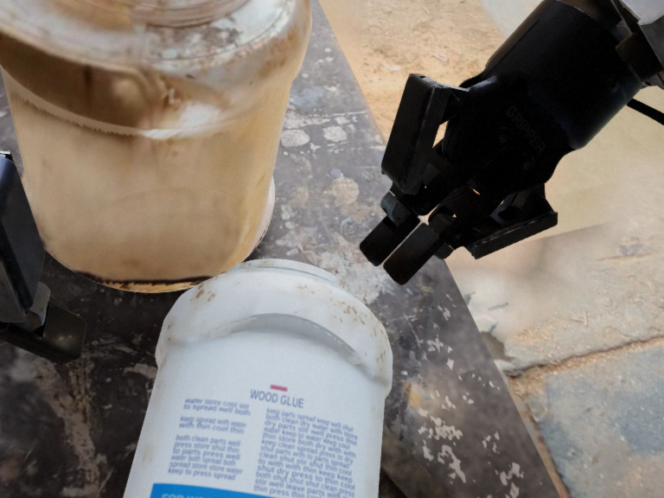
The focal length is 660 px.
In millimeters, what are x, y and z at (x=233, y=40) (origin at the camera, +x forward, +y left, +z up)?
(326, 49, 104)

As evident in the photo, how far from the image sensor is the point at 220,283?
33.9 cm

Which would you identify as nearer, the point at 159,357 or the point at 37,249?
the point at 37,249

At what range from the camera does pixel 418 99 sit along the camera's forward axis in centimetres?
34.5

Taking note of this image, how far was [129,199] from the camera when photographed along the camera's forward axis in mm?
374

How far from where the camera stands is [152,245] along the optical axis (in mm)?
412

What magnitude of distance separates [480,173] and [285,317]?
142 mm

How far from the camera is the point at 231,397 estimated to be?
12.04 inches

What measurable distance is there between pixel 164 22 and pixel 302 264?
143 mm

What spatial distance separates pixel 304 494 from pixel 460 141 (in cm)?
20.1

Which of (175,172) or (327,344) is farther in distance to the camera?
(175,172)

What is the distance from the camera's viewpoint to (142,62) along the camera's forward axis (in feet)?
1.006

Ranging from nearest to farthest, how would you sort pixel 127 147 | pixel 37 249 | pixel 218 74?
pixel 37 249 → pixel 218 74 → pixel 127 147

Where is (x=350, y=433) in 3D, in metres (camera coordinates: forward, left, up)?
(0.313, -0.009, -0.088)

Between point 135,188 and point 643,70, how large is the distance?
10.36 inches

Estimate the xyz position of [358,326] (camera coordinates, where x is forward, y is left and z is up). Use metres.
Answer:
(0.337, -0.014, -0.040)

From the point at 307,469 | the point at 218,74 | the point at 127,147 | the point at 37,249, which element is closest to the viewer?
the point at 37,249

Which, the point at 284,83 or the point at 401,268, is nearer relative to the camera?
the point at 284,83

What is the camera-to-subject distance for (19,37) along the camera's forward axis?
307 millimetres

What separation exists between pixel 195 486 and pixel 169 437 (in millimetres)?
27

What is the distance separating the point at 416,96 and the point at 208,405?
0.621 ft

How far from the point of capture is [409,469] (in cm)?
41.2

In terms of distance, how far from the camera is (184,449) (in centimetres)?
29.3
